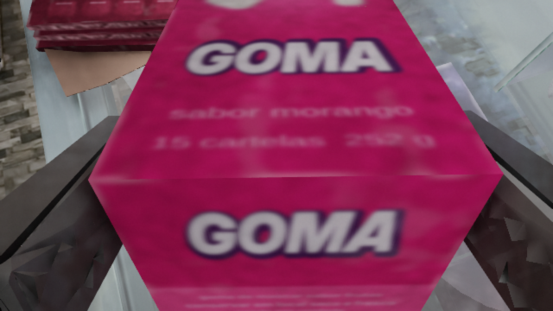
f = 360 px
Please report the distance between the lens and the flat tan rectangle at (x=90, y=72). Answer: ~8.8 inches.
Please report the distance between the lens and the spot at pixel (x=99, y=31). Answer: ~8.6 inches.
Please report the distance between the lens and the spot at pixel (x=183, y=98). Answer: ~2.4 inches.
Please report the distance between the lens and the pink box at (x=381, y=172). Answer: ~1.9 inches.
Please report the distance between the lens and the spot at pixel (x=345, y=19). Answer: ~3.2 inches.
